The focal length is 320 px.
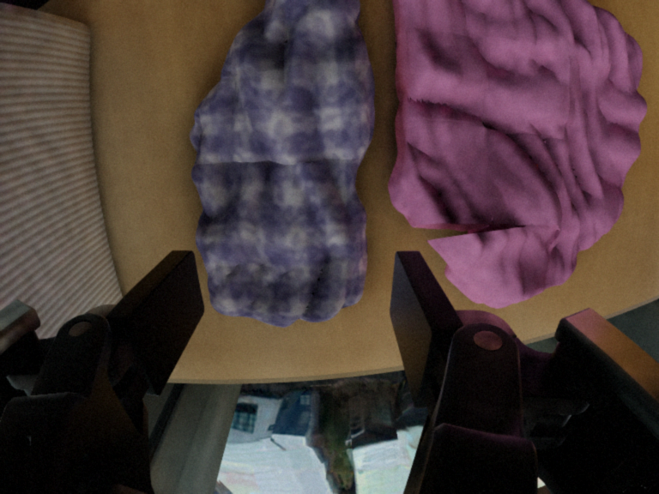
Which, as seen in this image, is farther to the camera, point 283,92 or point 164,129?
point 164,129

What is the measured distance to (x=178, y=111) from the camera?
0.707 feet

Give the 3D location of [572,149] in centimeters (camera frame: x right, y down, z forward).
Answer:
(18.8, -7.5, 18.8)

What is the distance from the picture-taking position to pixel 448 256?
185mm

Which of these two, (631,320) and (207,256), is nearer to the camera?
(207,256)

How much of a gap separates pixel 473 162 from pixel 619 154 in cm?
15.7

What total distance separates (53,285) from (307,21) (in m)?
0.257

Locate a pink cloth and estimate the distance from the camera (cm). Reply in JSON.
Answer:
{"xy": [527, 195], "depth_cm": 17.5}

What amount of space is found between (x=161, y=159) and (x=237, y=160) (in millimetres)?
83

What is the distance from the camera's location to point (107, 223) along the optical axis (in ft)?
0.827

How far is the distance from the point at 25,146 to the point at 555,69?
1.193 ft

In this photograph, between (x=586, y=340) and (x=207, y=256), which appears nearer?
(x=586, y=340)

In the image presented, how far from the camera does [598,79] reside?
0.523 feet

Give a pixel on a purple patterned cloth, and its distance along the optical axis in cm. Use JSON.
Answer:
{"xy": [300, 237], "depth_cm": 21.4}

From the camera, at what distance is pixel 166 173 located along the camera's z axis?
23.6 cm

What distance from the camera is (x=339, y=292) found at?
0.223m

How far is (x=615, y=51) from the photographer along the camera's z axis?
0.144 metres

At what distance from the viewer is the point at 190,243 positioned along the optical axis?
26.0 cm

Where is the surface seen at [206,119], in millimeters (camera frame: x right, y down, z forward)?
(-81, -84, 189)
